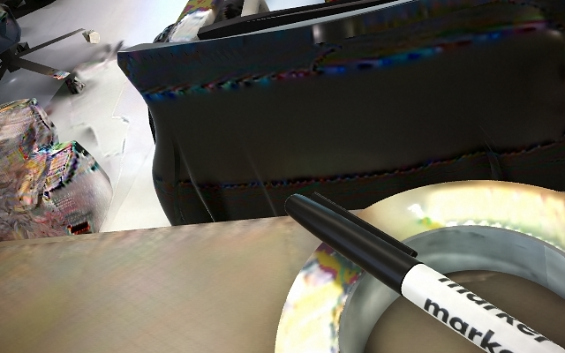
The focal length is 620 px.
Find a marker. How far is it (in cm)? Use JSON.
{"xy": [489, 334], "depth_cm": 15.8}
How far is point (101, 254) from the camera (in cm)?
28.3
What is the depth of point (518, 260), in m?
0.200
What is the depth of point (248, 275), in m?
0.245
